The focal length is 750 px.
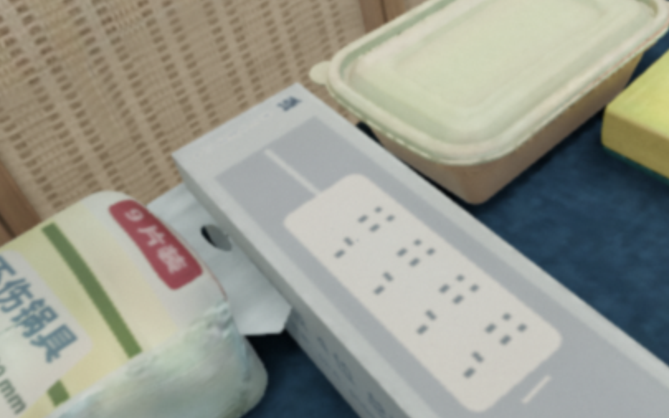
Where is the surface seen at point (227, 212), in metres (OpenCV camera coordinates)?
(-0.047, 0.001, 0.337)

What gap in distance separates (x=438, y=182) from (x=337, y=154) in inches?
3.29

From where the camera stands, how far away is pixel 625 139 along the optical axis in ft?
1.258

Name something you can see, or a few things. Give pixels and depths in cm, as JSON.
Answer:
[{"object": "white long box", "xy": [448, 308], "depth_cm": 27.6}]

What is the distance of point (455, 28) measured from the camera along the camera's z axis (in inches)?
16.56

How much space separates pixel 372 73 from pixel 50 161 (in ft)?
1.611

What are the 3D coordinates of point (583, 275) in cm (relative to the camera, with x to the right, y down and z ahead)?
(12.1, 3.2, 35.2)

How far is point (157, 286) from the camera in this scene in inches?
12.18

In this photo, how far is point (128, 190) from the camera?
854 millimetres

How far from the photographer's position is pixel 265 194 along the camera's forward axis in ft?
1.118

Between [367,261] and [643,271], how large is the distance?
143 millimetres

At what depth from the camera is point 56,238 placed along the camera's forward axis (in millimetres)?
338

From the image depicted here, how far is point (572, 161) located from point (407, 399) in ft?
0.688

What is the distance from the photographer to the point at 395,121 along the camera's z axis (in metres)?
0.370

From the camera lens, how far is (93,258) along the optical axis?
32.3 centimetres
